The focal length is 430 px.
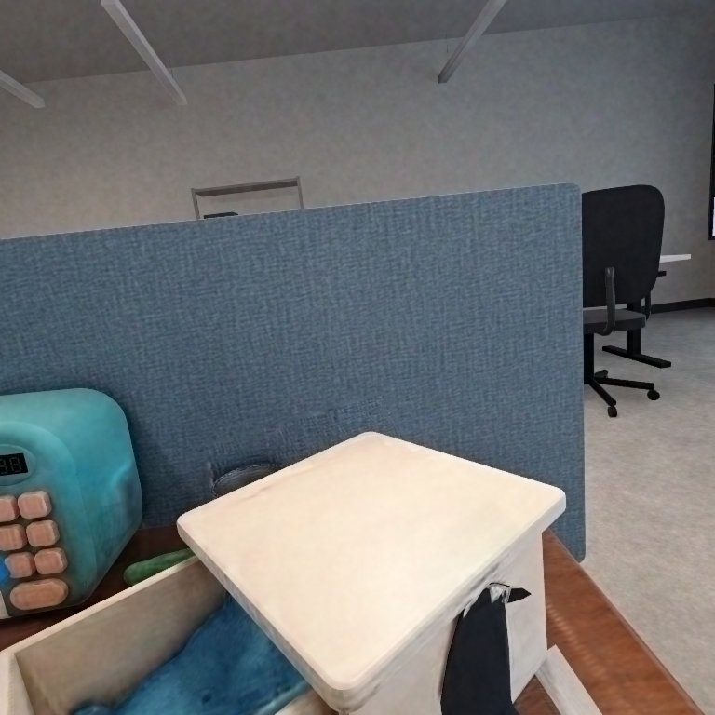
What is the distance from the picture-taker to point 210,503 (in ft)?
0.82

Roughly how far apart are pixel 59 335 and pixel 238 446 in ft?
0.63

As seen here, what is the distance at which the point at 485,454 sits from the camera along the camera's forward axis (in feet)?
1.44

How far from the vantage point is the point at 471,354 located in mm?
418

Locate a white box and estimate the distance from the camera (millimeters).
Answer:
(408, 614), 155 millimeters

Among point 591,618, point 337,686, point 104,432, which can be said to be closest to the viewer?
point 337,686

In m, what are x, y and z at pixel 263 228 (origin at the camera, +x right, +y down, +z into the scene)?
(-0.084, -0.115, 0.385)

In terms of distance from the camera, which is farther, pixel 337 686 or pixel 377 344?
pixel 377 344

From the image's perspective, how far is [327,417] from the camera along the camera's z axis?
1.389 ft

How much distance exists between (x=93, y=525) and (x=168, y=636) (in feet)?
0.49

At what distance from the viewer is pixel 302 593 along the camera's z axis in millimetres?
172

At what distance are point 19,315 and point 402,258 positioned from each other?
0.35 meters

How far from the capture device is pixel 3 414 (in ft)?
1.05

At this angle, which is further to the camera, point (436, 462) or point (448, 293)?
point (448, 293)

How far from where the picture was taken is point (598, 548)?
128.7 cm

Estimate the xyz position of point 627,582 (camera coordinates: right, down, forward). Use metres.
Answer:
(0.714, 0.596, 1.150)

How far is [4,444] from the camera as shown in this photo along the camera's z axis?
0.963 ft

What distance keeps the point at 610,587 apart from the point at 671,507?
49.1 centimetres
